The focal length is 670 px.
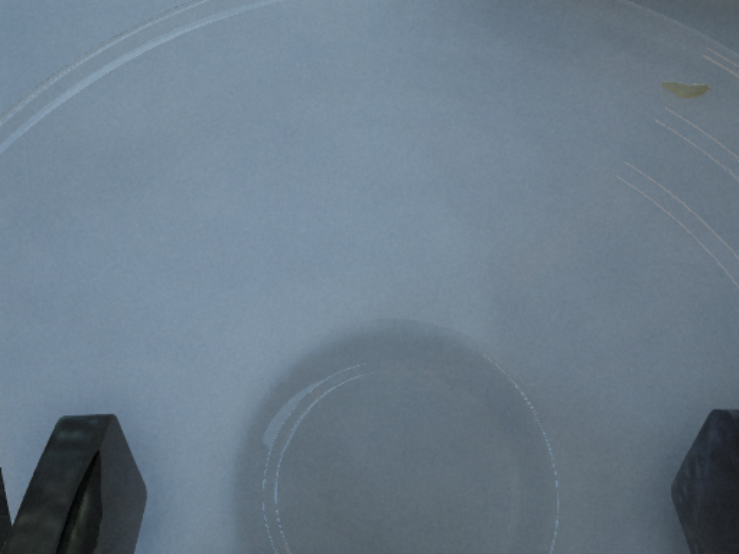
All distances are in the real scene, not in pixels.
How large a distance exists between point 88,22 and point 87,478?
0.112 m

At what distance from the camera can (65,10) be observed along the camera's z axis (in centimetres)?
15.3

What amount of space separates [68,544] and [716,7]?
0.163 metres

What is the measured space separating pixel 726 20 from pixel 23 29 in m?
0.157

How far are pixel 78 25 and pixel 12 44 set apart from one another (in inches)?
0.59

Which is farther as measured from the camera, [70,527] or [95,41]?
[95,41]

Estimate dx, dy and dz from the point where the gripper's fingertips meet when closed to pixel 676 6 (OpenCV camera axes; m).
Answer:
(0.063, -0.078, 0.048)

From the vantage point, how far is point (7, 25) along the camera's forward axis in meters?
0.151

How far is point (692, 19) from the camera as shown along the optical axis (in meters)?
0.151

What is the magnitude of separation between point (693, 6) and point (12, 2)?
15.4 cm

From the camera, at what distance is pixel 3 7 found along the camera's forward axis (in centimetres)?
15.3

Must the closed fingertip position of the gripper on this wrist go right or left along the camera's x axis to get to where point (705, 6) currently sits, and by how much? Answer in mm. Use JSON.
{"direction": "right", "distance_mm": 70}

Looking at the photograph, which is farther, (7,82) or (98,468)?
(7,82)

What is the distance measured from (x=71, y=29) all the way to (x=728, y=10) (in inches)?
5.80

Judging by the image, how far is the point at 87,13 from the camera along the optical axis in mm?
152

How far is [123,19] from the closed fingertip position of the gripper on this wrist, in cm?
10.8

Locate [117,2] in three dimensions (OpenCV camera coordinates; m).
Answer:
(-0.057, -0.063, 0.153)

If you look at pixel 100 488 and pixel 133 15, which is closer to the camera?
pixel 100 488

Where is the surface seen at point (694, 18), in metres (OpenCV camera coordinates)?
(0.073, -0.058, 0.151)

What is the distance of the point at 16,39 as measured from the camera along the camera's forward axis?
5.91 inches

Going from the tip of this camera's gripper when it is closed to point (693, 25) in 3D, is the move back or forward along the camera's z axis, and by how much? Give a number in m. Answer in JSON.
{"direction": "forward", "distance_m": 0.046}

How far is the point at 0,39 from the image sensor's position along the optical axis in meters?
0.150

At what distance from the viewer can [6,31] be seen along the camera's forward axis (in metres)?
0.151

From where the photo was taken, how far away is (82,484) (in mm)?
80

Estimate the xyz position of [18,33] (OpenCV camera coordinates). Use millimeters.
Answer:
(-79, -54, 151)
